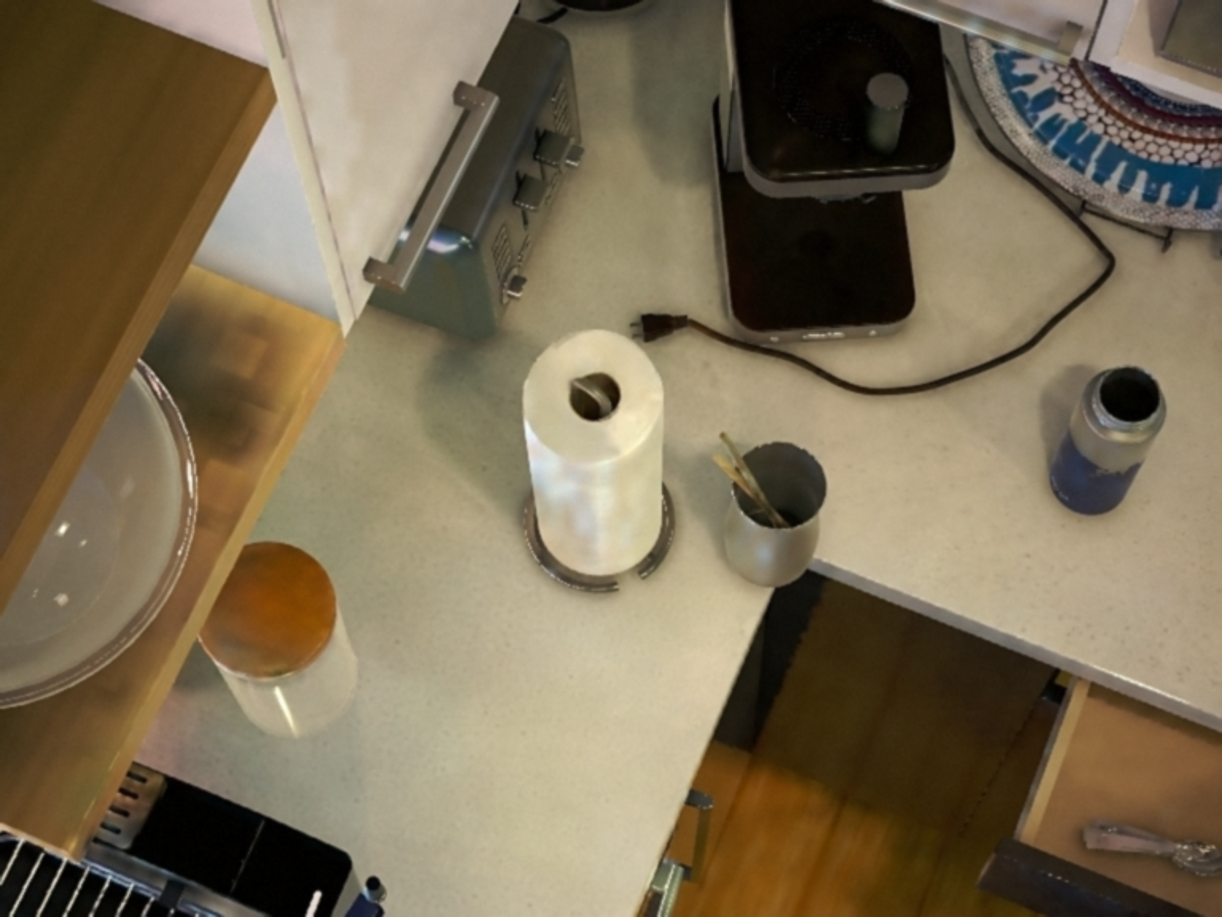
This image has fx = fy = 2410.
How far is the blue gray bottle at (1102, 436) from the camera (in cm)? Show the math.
Physical size ≈ 7.4 cm
Endpoints: (1069, 420), (1145, 458)
Size in pixels = √((1145 - 1069)² + (458 - 420)²) = 85 px
Depth = focal length · physical size / size in pixels = 2410 · 7.4 / 85 = 209.8 cm
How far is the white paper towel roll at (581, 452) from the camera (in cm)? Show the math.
Physical size ≈ 11.1 cm
Endpoints: (528, 452), (661, 452)
Size in pixels = 661 - 528 = 133 px
Depth = focal length · physical size / size in pixels = 2410 · 11.1 / 133 = 201.1 cm
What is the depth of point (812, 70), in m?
2.009
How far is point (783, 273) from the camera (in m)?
2.280
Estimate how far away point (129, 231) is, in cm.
135.7
